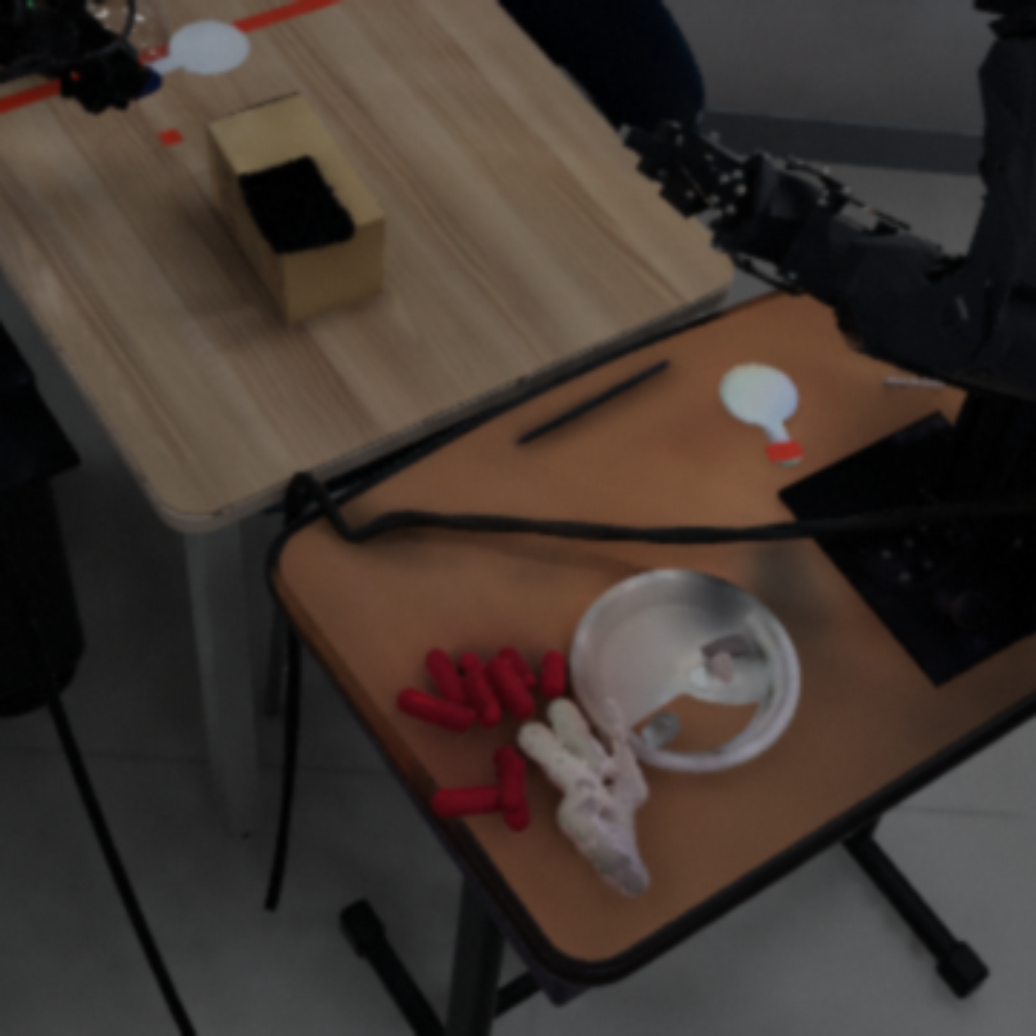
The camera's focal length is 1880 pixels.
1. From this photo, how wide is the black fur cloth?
0.07 m.
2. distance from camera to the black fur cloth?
1.65 m.
